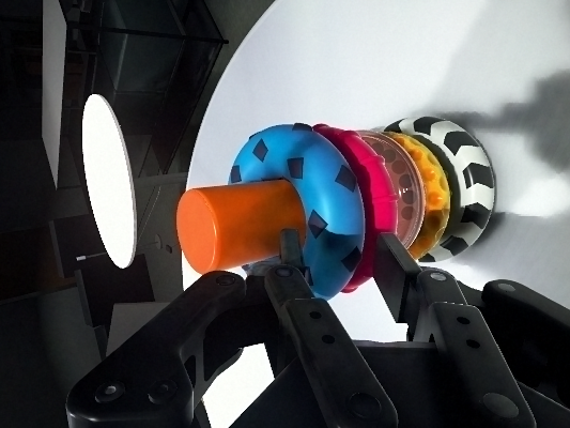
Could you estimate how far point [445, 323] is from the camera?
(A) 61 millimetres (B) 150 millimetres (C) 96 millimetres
C

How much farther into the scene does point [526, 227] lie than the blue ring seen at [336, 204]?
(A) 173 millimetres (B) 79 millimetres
B

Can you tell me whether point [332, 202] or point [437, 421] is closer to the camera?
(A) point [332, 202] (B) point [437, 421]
B

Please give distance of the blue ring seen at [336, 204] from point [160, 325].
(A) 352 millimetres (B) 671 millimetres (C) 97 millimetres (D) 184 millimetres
C

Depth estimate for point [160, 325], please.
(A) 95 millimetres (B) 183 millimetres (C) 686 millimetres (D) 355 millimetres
A

